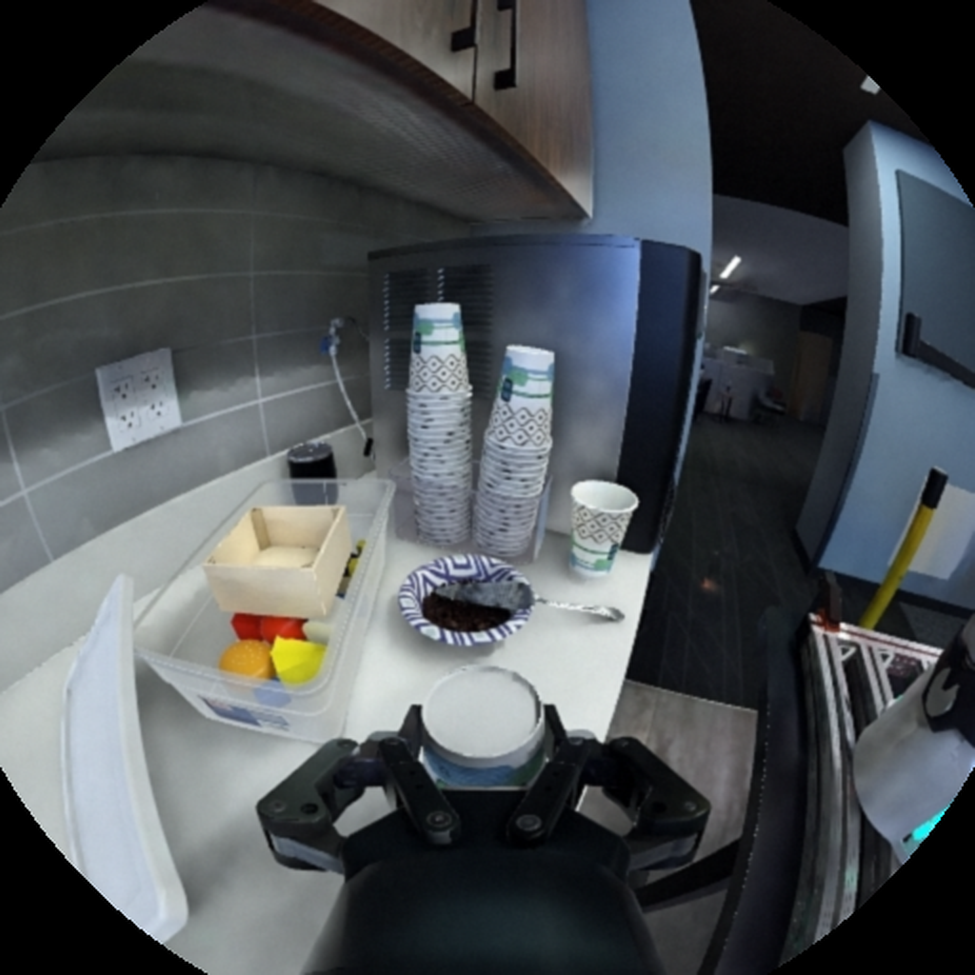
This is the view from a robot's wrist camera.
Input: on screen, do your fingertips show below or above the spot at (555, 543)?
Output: Below.
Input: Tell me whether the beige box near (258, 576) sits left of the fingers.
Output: Yes.
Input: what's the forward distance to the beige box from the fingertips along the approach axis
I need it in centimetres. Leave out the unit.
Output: 13.7
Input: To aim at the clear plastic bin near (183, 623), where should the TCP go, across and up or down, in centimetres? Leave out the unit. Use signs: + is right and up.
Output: -29.2, 0.0
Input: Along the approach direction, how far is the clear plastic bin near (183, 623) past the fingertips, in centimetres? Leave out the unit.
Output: 10.1
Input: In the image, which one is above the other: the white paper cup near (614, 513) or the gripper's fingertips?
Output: The white paper cup near (614, 513).
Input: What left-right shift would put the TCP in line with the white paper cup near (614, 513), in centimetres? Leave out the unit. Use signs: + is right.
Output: 15.0
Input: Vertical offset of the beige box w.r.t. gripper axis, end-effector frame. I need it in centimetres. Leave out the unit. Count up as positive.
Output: 5.2
